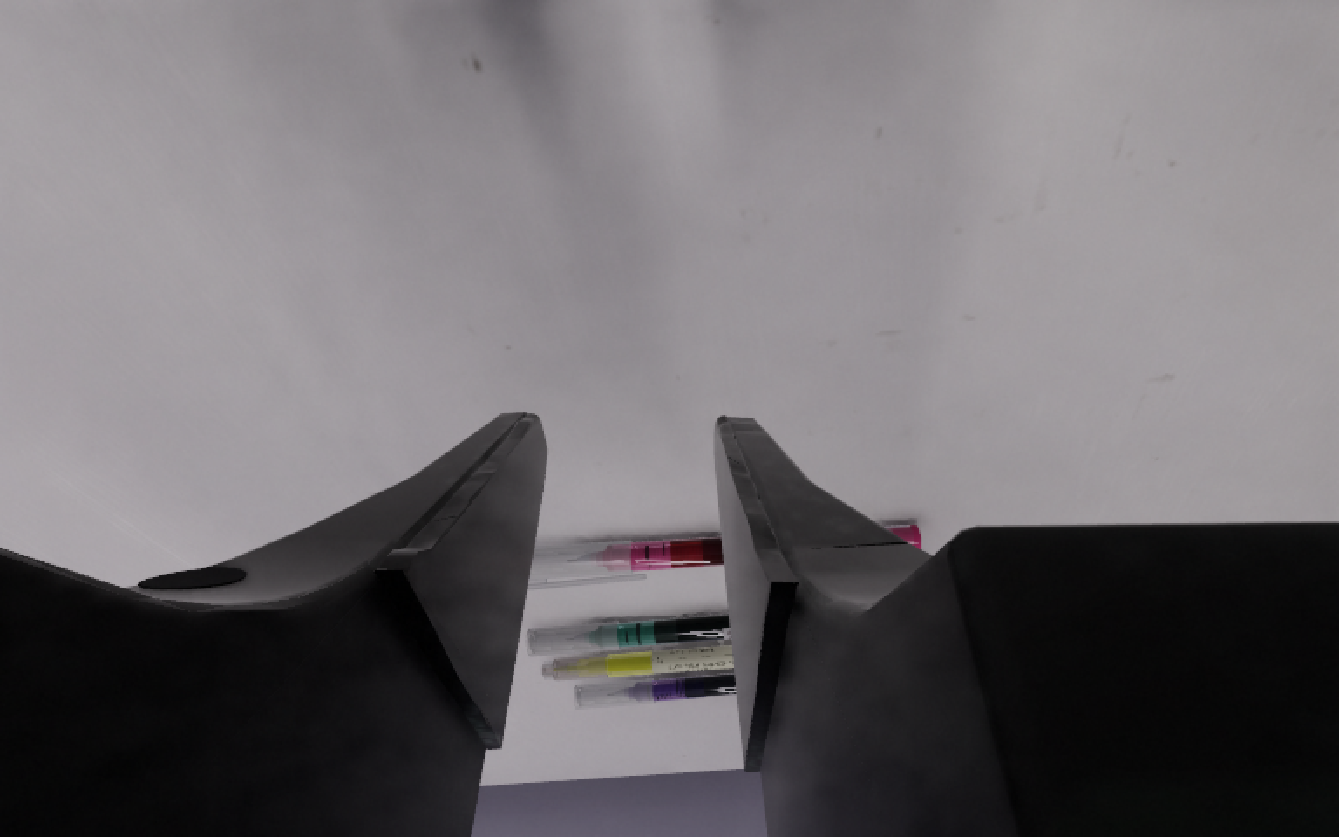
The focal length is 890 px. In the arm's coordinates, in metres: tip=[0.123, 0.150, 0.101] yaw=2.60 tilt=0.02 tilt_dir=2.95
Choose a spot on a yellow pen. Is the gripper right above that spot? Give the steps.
Yellow pen: pixel (640, 660)
Spot straight below the gripper: (626, 140)
Error right in the image ~ -0.010 m
Error up in the image ~ -0.279 m
Image right, in the arm's axes = (cos(yaw), sin(yaw)) = (cos(2.60), sin(2.60)) = (-0.857, 0.516)
Image up, in the arm's axes = (-sin(yaw), cos(yaw)) = (-0.516, -0.857)
Move = error right * image right + error up * image up = -0.010 * (-0.857, 0.516) + (-0.279) * (-0.516, -0.857) = (0.153, 0.234) m
Target = tip + move = (0.123, 0.150) + (0.153, 0.234) = (0.276, 0.384) m
Distance to move = sqrt(0.153**2 + 0.234**2) = 0.280 m
Lined up (within 0.02 m)? 0.280 >= 0.02, so no
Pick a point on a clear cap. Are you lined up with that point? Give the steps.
Clear cap: pixel (565, 562)
Spot straight below the gripper: (626, 140)
Error right in the image ~ -0.032 m
Error up in the image ~ -0.171 m
Image right, in the arm's axes = (cos(yaw), sin(yaw)) = (cos(2.60), sin(2.60)) = (-0.857, 0.516)
Image up, in the arm's axes = (-sin(yaw), cos(yaw)) = (-0.516, -0.857)
Move = error right * image right + error up * image up = -0.032 * (-0.857, 0.516) + (-0.171) * (-0.516, -0.857) = (0.116, 0.130) m
Target = tip + move = (0.123, 0.150) + (0.116, 0.130) = (0.239, 0.280) m
Distance to move = sqrt(0.116**2 + 0.130**2) = 0.174 m
Lined up (within 0.02 m)? 0.174 >= 0.02, so no
